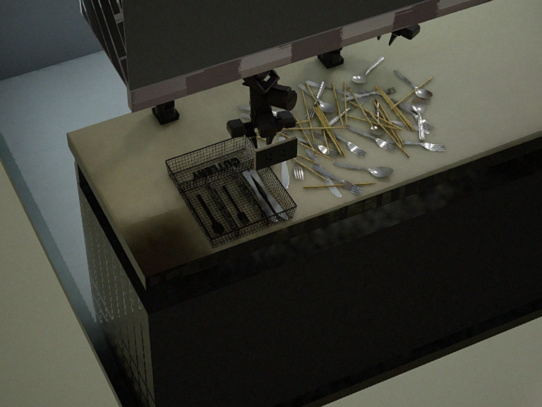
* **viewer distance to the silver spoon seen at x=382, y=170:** 3.66 meters.
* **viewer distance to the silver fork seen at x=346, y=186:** 3.61 meters.
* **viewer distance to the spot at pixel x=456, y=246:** 3.99 meters.
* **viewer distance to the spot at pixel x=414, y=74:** 3.95 meters.
